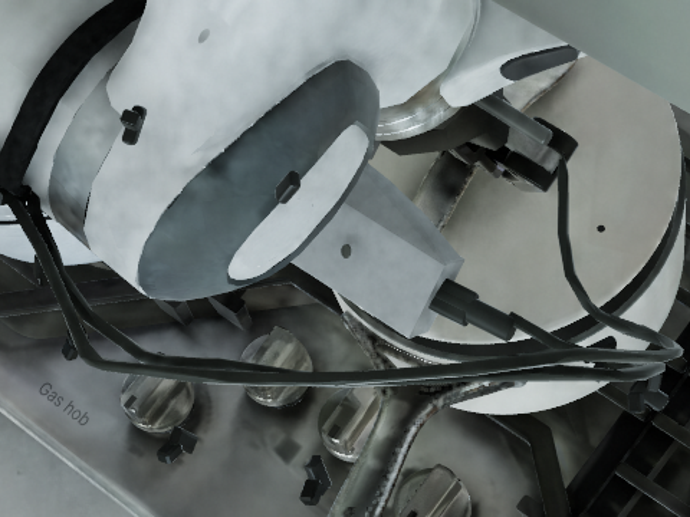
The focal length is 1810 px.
Q1. What is the range offset of pixel (x=327, y=411) behind pixel (x=367, y=142)?
A. 9.2 in
B. 16.0 in
A1. B. 16.0 in

Q2. Where along the depth axis is pixel (x=357, y=491), counting from the camera?
A. 11.6 in
B. 20.2 in
C. 35.3 in
D. 6.6 in
A2. C. 35.3 in

Q3. How far does pixel (x=309, y=43) lie from the point of view of this shot?
A. 23.8 in
B. 16.6 in
A3. A. 23.8 in

Q4. Estimate how far from the lens pixel (x=666, y=124) is.
A. 53.7 in
B. 36.6 in
A4. B. 36.6 in

Q5. Tell me how far into the scene pixel (x=620, y=260) sits, measured from the camera.
A. 35.5 in
B. 18.1 in
A5. A. 35.5 in

